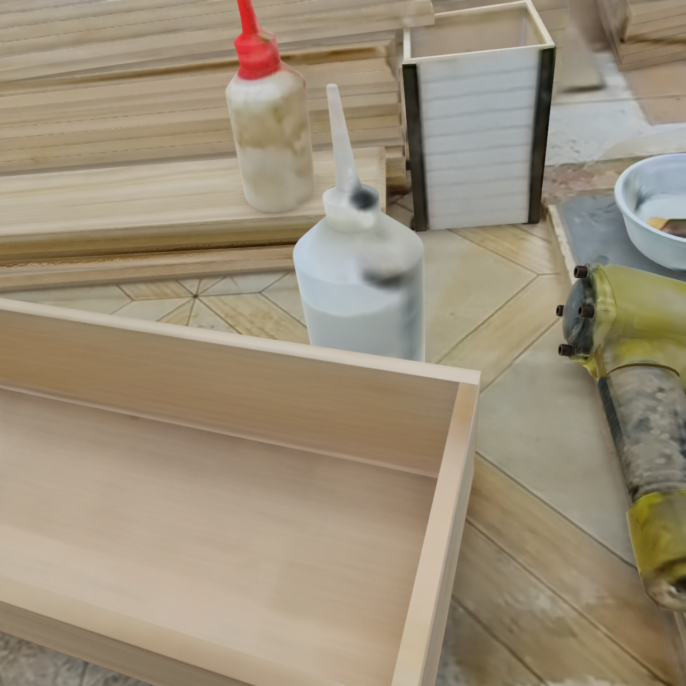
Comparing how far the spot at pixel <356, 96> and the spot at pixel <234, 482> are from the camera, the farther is the spot at pixel <356, 96>.
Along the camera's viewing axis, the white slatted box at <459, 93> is 17.6 inches out.
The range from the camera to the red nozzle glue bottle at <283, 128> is 16.7 inches.
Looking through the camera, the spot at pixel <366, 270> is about 12.4 inches away.
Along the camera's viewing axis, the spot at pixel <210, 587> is 13.3 inches out.
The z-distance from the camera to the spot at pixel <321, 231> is 12.8 inches.
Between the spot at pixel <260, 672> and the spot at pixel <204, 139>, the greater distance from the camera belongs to the spot at pixel <204, 139>.
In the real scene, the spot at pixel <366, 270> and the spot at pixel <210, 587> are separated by 7.7 inches, point to point.
